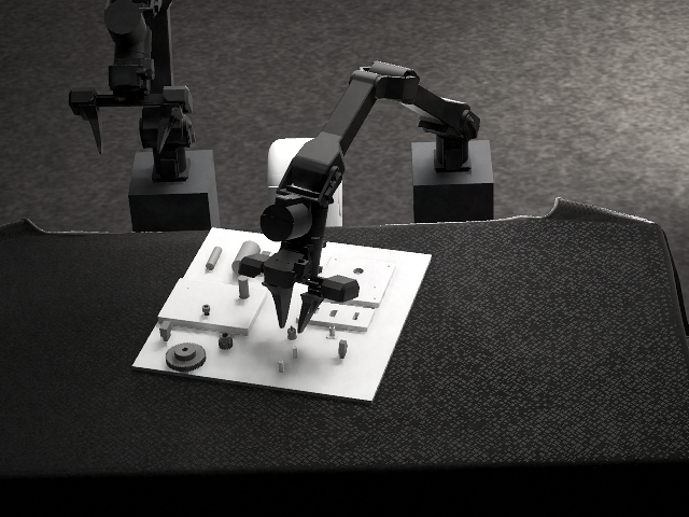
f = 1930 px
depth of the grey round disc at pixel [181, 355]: 297 centimeters
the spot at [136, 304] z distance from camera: 313 centimeters
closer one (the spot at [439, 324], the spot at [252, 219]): the spot at [439, 324]
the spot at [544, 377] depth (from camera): 293 centimeters
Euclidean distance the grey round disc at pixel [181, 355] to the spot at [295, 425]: 23 centimeters
